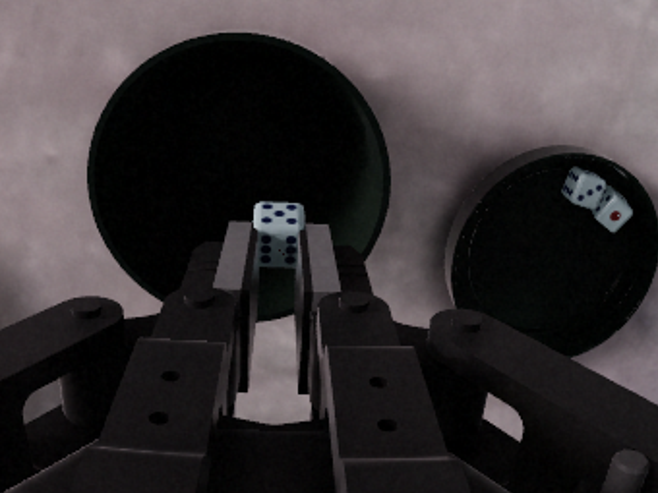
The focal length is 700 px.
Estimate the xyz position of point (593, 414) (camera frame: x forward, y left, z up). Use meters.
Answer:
(0.090, -0.036, -0.023)

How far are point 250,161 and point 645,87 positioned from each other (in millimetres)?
146

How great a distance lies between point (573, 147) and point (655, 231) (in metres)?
0.046

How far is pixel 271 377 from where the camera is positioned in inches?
10.74

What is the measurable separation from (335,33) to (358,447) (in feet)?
0.574

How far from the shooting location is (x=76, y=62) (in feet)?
0.729

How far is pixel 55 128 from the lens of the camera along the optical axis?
230 millimetres

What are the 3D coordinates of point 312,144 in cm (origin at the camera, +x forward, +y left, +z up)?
(23.4, 0.5, 3.4)

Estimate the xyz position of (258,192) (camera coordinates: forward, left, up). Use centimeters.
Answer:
(24.0, 2.4, 1.9)

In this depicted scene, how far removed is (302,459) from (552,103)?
0.628ft

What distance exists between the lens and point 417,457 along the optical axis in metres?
0.074

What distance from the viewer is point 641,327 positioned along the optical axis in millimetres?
275

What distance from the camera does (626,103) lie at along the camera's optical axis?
239 millimetres

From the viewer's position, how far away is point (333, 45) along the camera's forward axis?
226mm

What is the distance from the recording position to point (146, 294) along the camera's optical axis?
10.09 inches

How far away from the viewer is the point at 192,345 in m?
0.093
